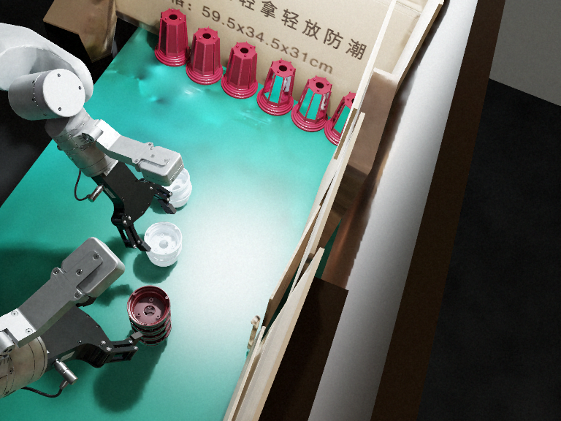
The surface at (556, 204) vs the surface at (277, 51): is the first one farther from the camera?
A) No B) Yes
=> B
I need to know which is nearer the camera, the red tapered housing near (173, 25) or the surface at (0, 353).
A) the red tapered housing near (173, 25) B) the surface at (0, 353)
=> B
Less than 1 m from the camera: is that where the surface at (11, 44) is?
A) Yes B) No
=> A
